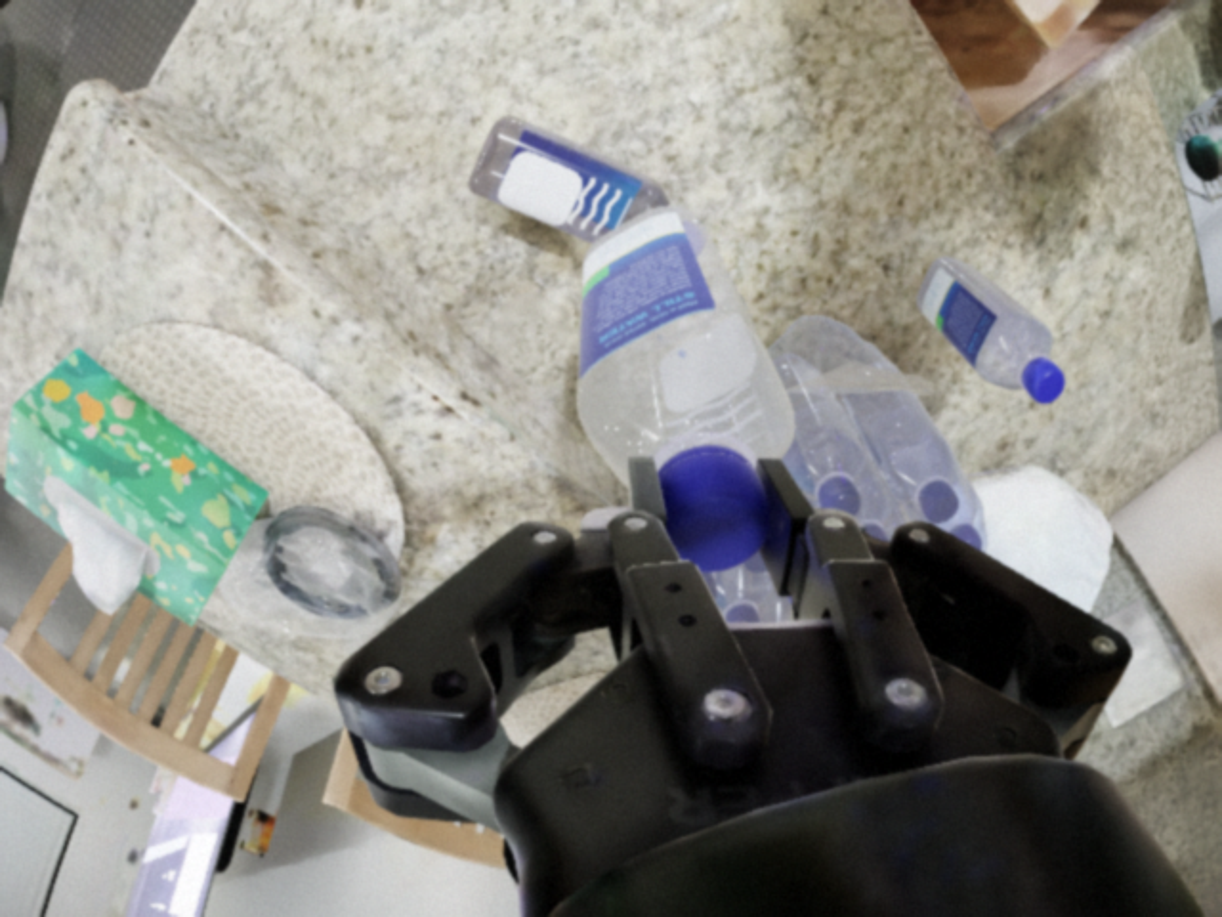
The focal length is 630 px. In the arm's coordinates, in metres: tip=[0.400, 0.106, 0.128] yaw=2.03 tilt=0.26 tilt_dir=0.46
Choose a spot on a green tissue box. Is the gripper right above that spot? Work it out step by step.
Green tissue box: at (193, 503)
Where the gripper would land: (663, 288)
Offset right in the picture ≈ -0.361 m
Offset up in the picture ≈ -0.183 m
Picture right, in the arm's axes = (cos(yaw), sin(yaw)) = (cos(2.03), sin(2.03)) = (-0.443, 0.896)
Picture up, in the arm's axes = (-sin(yaw), cos(yaw)) = (-0.896, -0.443)
Move = offset right × picture right + offset up × picture up = -0.361 × (-0.443, 0.896) + (-0.183) × (-0.896, -0.443) = (0.324, -0.242) m
New position = tip + move = (0.400, 0.106) + (0.324, -0.242) = (0.724, -0.136) m
Length of the move = √(0.324² + (-0.242)²) = 0.404 m
Lined up (within 0.02 m)? 0.404 ≥ 0.02, so no
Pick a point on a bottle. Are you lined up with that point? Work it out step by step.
Bottle: at (699, 341)
Where the gripper would land: (663, 288)
Offset right in the picture ≈ -0.002 m
Offset up in the picture ≈ 0.034 m (measured in the arm's xy plane; from this camera angle, the point appears below the landing spot)
Picture right, in the arm's axes = (cos(yaw), sin(yaw)) = (cos(2.03), sin(2.03)) = (-0.443, 0.896)
Picture up, in the arm's axes = (-sin(yaw), cos(yaw)) = (-0.896, -0.443)
Move = offset right × picture right + offset up × picture up = -0.002 × (-0.443, 0.896) + 0.034 × (-0.896, -0.443) = (-0.030, -0.017) m
New position = tip + move = (0.400, 0.106) + (-0.030, -0.017) = (0.370, 0.089) m
Length of the move = √((-0.030)² + (-0.017)²) = 0.034 m
Lined up (within 0.02 m)? 0.034 ≥ 0.02, so no
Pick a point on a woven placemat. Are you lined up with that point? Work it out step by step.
Woven placemat: at (216, 409)
Where the gripper would land: (663, 288)
Offset right in the picture ≈ -0.347 m
Offset up in the picture ≈ -0.131 m
Picture right, in the arm's axes = (cos(yaw), sin(yaw)) = (cos(2.03), sin(2.03)) = (-0.443, 0.896)
Picture up, in the arm's axes = (-sin(yaw), cos(yaw)) = (-0.896, -0.443)
Move = offset right × picture right + offset up × picture up = -0.347 × (-0.443, 0.896) + (-0.131) × (-0.896, -0.443) = (0.271, -0.253) m
New position = tip + move = (0.400, 0.106) + (0.271, -0.253) = (0.671, -0.147) m
Length of the move = √(0.271² + (-0.253)²) = 0.371 m
Lined up (within 0.02 m)? 0.371 ≥ 0.02, so no
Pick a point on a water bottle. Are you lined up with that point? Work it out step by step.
Water bottle: at (581, 193)
Where the gripper would land: (663, 288)
Offset right in the picture ≈ -0.045 m
Offset up in the picture ≈ 0.010 m
Picture right, in the arm's axes = (cos(yaw), sin(yaw)) = (cos(2.03), sin(2.03)) = (-0.443, 0.896)
Picture up, in the arm's axes = (-sin(yaw), cos(yaw)) = (-0.896, -0.443)
Move = offset right × picture right + offset up × picture up = -0.045 × (-0.443, 0.896) + 0.010 × (-0.896, -0.443) = (0.011, -0.045) m
New position = tip + move = (0.400, 0.106) + (0.011, -0.045) = (0.411, 0.061) m
Length of the move = √(0.011² + (-0.045)²) = 0.046 m
Lined up (within 0.02 m)? 0.046 ≥ 0.02, so no
